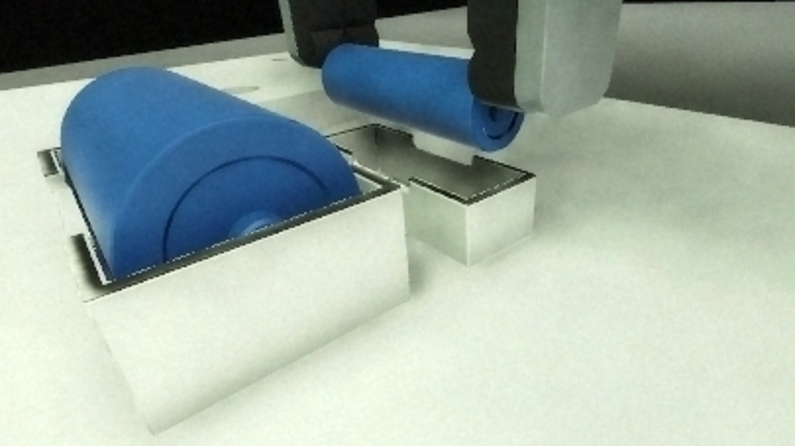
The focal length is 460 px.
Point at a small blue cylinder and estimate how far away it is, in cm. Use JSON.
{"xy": [366, 71], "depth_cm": 9.5}
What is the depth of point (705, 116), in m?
0.159
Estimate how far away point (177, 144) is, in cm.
5.0
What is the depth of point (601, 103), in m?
0.181
